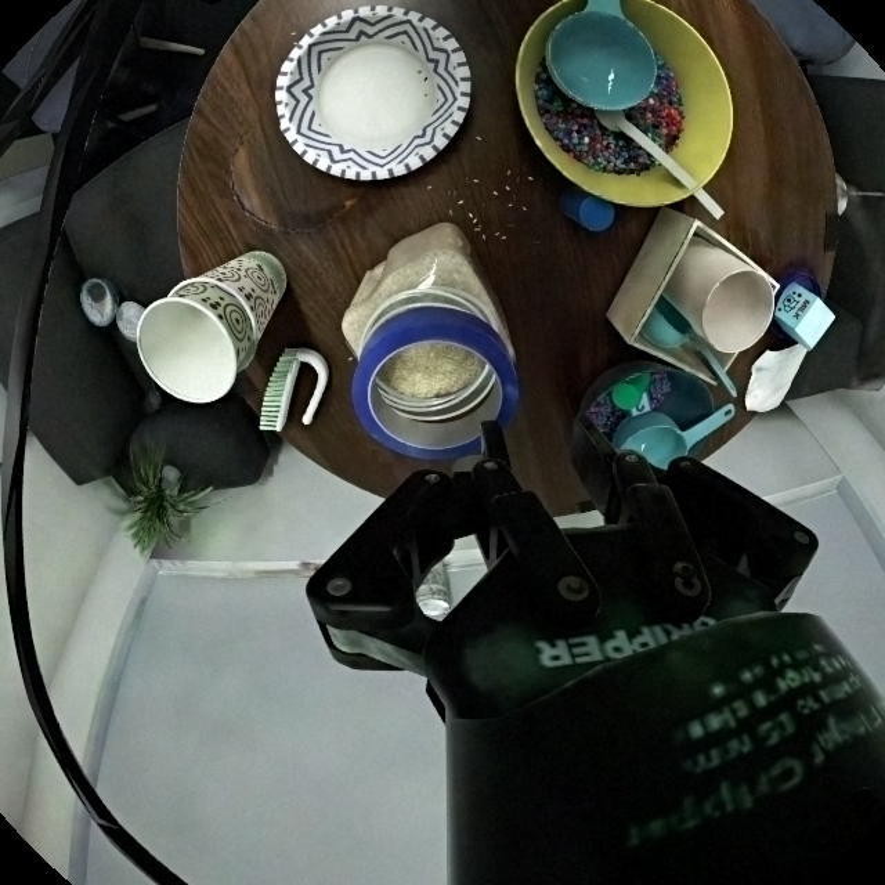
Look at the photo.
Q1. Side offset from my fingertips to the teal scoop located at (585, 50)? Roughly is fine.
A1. 6cm right or so.

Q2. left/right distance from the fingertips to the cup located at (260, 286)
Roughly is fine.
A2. For the cup located at (260, 286): 19cm left.

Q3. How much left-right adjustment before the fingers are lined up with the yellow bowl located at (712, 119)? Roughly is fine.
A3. About 17cm right, I think.

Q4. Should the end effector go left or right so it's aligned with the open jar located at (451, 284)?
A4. For the open jar located at (451, 284), it's left.

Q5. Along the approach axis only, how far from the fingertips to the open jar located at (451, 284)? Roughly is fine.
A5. The open jar located at (451, 284): 10cm.

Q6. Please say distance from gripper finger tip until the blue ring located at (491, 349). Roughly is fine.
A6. Looks like 6cm.

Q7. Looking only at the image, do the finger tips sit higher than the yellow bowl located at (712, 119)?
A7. No.

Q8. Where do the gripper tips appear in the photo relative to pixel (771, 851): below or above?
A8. The gripper tips appear above pixel (771, 851) in the photo.

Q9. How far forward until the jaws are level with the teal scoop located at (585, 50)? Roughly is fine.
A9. Looks like 14cm.

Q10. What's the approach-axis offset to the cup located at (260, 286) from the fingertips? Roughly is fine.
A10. Something like 15cm.

